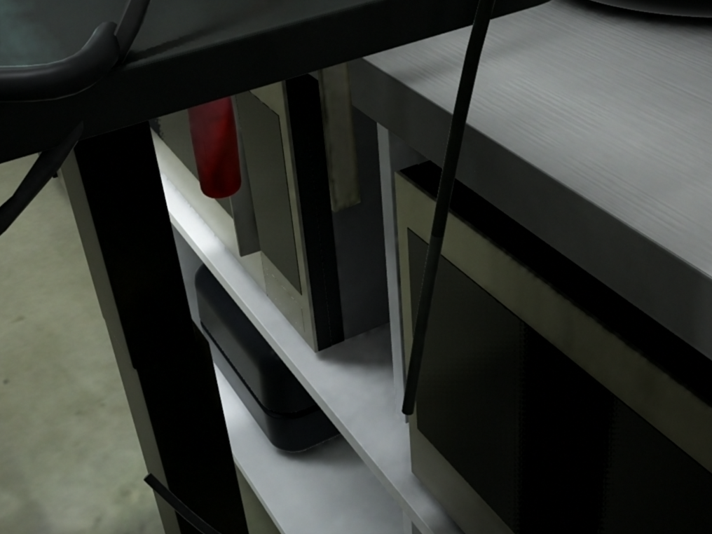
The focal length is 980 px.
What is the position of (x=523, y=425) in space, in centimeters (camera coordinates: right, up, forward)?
(11.1, -10.5, 65.0)

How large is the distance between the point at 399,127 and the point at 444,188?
0.919ft

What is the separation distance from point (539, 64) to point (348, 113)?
0.113 metres

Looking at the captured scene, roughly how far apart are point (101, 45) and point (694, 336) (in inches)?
10.69

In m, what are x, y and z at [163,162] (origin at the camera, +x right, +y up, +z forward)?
(-0.259, 0.141, 1.326)

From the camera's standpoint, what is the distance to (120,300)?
0.599 m

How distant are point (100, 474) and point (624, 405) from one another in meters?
1.229

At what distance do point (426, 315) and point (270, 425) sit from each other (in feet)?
3.614

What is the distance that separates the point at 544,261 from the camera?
58.9 cm

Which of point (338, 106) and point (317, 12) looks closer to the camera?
point (317, 12)

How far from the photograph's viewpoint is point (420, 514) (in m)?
0.834

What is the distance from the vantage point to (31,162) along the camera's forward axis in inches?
99.67

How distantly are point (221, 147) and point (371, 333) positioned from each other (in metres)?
0.564

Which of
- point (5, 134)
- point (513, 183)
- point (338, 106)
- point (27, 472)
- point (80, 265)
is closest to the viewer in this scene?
point (5, 134)

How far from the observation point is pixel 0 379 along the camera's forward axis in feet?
5.969

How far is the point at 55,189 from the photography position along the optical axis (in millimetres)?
2405

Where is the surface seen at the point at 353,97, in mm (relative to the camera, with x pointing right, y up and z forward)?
(-2, 106, 614)

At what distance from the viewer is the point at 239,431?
4.837 ft

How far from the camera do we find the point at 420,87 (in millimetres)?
545

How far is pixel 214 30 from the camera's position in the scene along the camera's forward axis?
10.26 inches

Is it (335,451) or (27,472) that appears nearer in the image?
(335,451)

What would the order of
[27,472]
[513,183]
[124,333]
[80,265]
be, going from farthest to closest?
[80,265]
[27,472]
[124,333]
[513,183]

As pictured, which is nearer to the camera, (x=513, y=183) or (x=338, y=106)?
(x=513, y=183)
